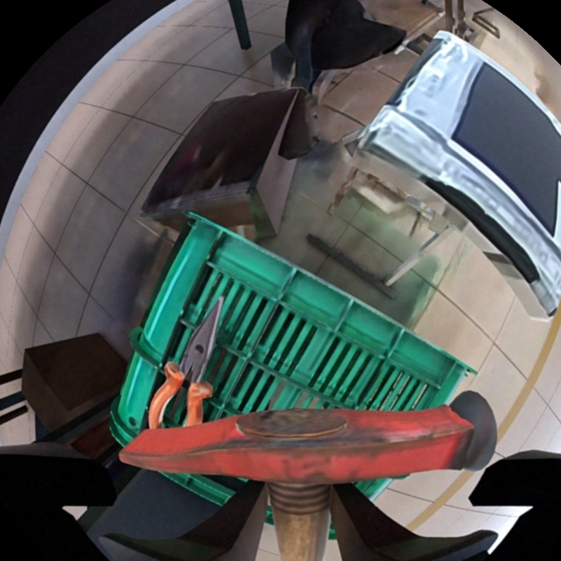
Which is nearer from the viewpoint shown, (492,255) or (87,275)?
(492,255)

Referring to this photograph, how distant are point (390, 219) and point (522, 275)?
2.218 feet

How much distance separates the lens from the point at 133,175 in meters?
0.89

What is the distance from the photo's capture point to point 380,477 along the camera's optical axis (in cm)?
6.3

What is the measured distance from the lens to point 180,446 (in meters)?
0.08

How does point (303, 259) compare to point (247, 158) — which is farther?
point (303, 259)

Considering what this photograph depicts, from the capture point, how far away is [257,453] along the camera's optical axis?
0.219 feet

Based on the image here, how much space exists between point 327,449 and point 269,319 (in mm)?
146

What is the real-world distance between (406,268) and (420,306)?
0.693 ft

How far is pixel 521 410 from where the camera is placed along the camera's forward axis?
0.69m

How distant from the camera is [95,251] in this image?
89.4cm

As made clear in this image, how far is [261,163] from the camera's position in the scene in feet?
1.46

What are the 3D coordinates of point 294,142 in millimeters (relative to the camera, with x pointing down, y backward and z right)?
(-326, -515, 29)

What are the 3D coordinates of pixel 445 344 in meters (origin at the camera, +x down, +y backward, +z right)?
(0.233, -0.761, 0.626)

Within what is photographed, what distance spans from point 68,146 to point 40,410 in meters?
1.44

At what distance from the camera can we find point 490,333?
742 millimetres

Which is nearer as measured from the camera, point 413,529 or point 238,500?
point 238,500
